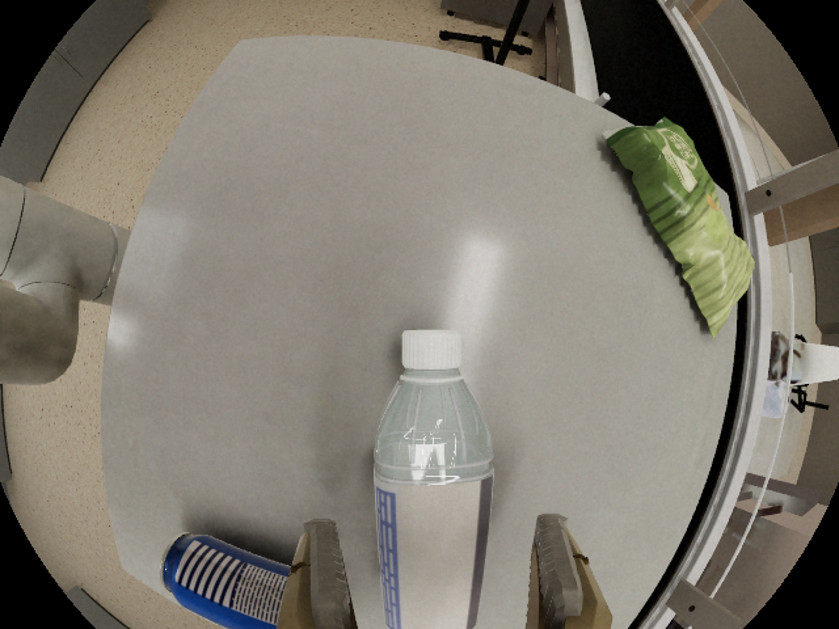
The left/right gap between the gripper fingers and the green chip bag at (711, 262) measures 24cm to the right.
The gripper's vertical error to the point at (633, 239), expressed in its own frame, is 18cm up.
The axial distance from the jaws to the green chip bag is 3cm.
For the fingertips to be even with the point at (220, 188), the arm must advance 3cm.
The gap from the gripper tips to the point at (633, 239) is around 25cm.
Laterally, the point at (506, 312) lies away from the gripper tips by 5cm to the right.
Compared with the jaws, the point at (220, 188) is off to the left.
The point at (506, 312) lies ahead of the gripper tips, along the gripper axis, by 4cm.
